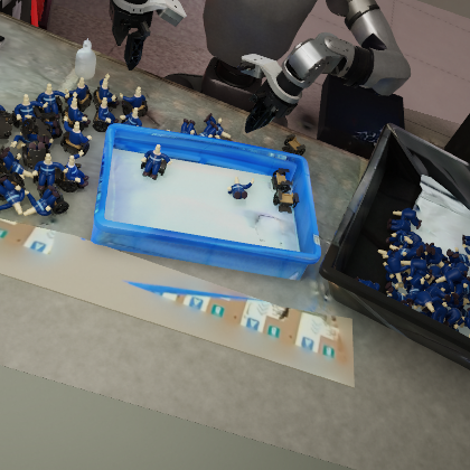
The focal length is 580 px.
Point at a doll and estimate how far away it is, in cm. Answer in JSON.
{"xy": [72, 180], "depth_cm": 92.5}
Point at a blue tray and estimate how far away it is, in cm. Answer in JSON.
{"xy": [128, 133], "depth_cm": 100.7}
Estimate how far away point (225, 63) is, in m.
1.28
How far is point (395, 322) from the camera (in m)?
0.95
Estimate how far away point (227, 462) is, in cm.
76.5
